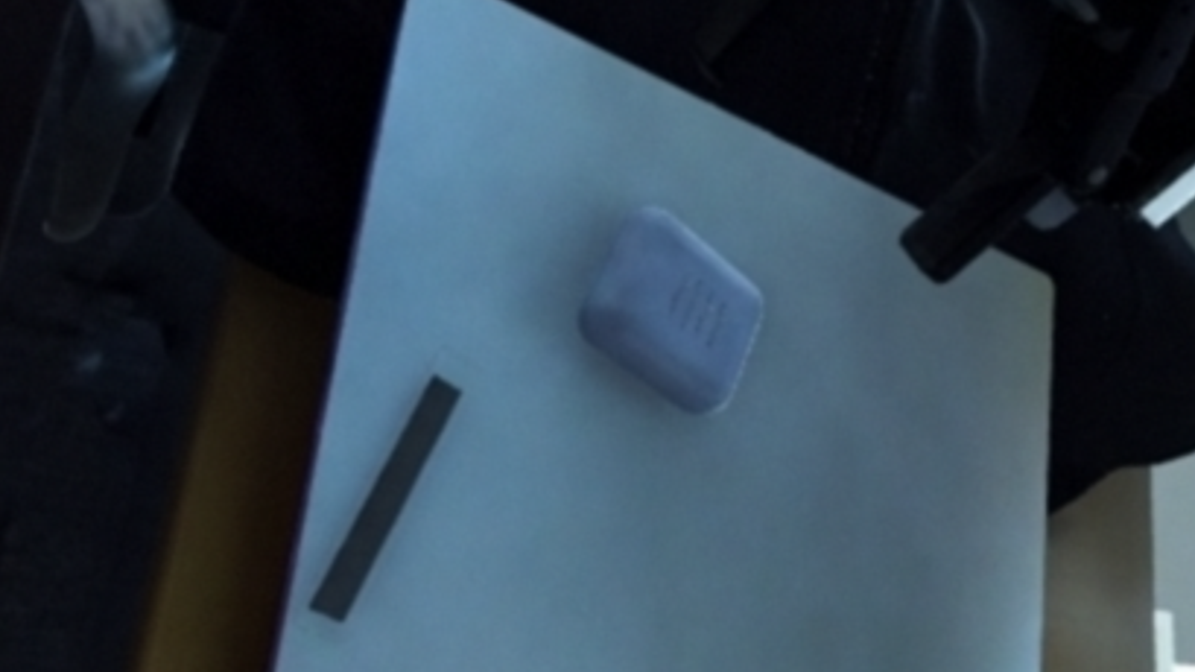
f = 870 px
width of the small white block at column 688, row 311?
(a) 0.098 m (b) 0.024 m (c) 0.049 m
(c) 0.049 m
